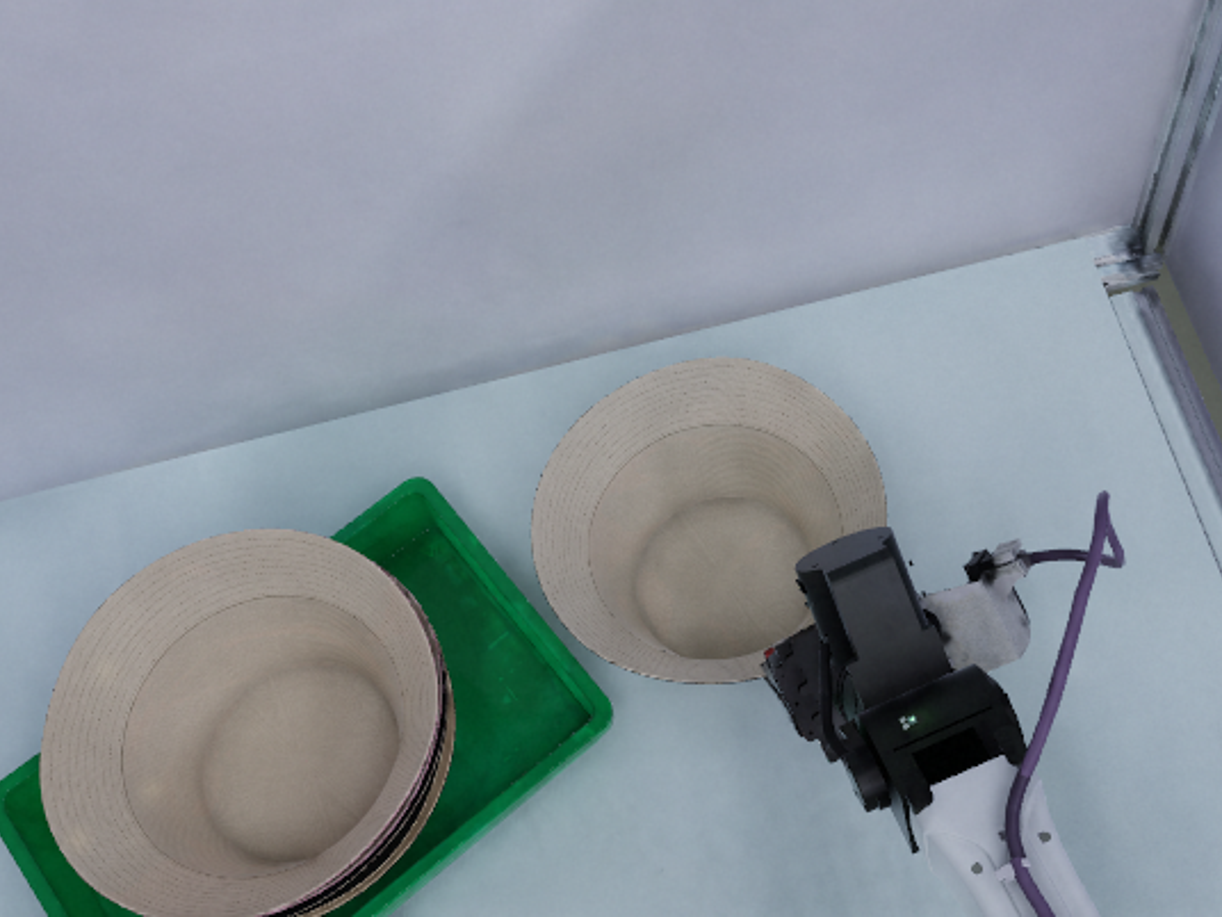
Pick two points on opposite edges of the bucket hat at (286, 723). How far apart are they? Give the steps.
Actual size ≈ 24.4 cm
Edge pixels: (45, 723), (435, 723)
Apparent size = 435 - 45 = 390 px
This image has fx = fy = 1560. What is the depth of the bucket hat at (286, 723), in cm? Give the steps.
Depth = focal length · actual size / apparent size = 1560 · 24.4 / 390 = 97.6 cm
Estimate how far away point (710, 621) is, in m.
1.164
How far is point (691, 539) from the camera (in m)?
1.197
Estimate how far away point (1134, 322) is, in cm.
129.4
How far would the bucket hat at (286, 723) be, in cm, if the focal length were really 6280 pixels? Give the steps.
Depth = focal length · actual size / apparent size = 6280 · 24.4 / 390 = 392.9 cm
